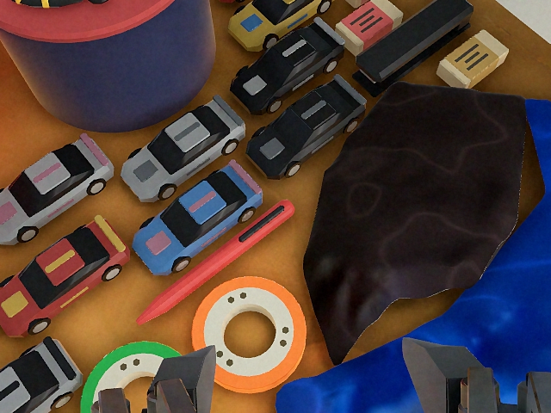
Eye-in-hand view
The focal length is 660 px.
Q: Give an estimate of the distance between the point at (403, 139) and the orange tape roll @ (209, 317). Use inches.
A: About 5.2in, straight-line.
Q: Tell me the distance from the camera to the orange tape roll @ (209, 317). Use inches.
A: 11.9in from the camera.
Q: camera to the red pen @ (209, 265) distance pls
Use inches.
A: Depth: 12.4in.
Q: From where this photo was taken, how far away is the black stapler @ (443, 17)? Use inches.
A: I'd estimate 14.3in.
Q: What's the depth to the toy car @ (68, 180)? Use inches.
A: That's 12.8in.
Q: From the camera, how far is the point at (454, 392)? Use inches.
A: Depth: 6.6in.
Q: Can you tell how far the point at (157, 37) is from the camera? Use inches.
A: Estimated at 12.0in.
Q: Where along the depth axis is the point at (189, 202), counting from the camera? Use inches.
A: The depth is 12.5in.
